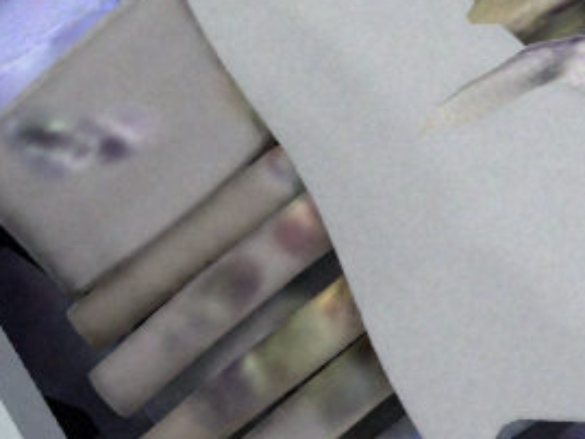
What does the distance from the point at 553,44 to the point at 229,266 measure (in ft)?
0.573

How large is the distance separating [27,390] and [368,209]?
16.6 centimetres

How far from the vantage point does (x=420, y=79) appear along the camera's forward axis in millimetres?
424

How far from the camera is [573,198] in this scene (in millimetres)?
396

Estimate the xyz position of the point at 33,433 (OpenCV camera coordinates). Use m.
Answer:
(-0.075, 0.062, 0.278)

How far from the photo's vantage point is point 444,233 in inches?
15.50

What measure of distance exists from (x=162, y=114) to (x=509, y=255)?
0.177 meters

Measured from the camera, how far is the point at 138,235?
43.4 cm

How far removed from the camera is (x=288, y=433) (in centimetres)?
40.0

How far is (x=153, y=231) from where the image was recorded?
43.4 centimetres

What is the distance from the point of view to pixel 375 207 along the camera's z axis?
1.328 ft

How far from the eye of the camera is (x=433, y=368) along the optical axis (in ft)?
1.265

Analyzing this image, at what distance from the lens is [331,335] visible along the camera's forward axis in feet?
1.328

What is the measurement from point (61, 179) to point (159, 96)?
0.199 ft

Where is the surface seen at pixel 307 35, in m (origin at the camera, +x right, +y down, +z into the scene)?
(0.007, -0.086, 0.446)

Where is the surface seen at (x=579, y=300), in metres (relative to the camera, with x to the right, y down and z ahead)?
(0.118, 0.034, 0.387)

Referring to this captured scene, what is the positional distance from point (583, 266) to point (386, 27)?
0.465ft
